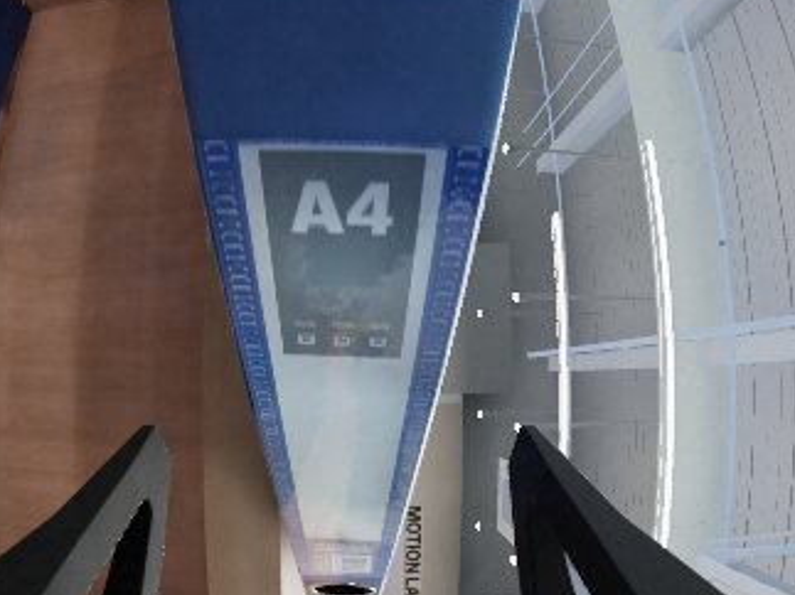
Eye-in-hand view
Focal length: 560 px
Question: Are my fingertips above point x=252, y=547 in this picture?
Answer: Yes.

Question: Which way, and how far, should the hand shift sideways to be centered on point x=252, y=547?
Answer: 1.1 in left, more or less.

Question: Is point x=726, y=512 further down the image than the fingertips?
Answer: Yes.

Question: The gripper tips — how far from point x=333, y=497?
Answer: I estimate 1.4 in.

